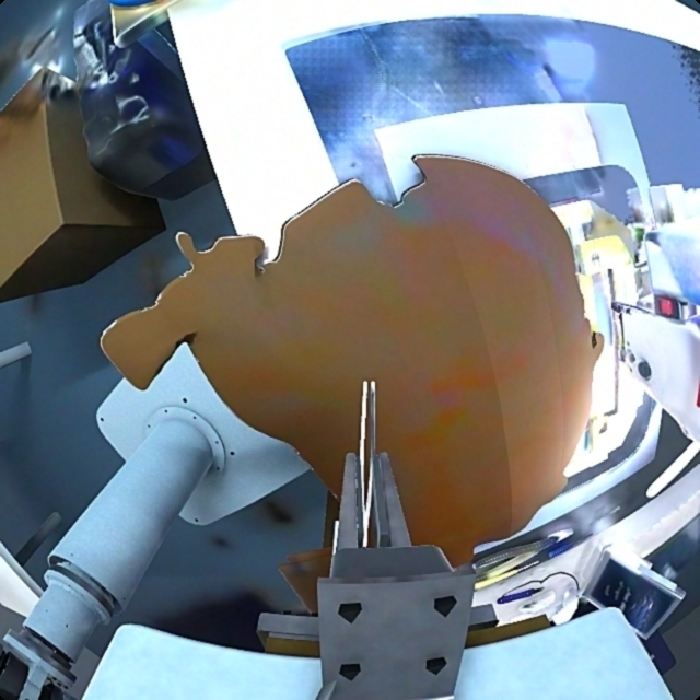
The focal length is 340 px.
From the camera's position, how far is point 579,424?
0.34 meters

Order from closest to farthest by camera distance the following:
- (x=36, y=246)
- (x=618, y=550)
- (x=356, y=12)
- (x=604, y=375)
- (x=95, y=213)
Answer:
(x=356, y=12) → (x=604, y=375) → (x=618, y=550) → (x=36, y=246) → (x=95, y=213)

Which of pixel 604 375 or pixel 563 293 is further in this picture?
pixel 604 375

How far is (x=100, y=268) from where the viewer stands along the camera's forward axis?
98.2 centimetres

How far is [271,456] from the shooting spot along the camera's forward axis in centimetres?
83.5

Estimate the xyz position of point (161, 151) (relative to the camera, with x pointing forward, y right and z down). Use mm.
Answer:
(628, -453, -477)

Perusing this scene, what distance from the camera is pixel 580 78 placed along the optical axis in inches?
9.90

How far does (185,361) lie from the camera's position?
2.496ft

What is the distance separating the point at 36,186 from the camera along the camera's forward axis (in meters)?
0.48

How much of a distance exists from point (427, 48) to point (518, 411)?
399 millimetres

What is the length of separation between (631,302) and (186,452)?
0.88 meters

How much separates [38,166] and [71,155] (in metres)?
0.10

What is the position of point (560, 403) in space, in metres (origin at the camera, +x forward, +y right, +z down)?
(0.320, 0.232, 0.058)

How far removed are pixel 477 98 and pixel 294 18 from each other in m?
0.22

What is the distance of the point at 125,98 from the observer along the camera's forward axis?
0.49 metres

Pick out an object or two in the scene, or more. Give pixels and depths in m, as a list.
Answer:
- pliers (528, 552): 0.433 m
- thin tweezers (372, 452): 0.152 m

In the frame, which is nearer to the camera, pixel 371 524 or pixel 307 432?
pixel 307 432

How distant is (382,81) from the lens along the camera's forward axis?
26.9 cm
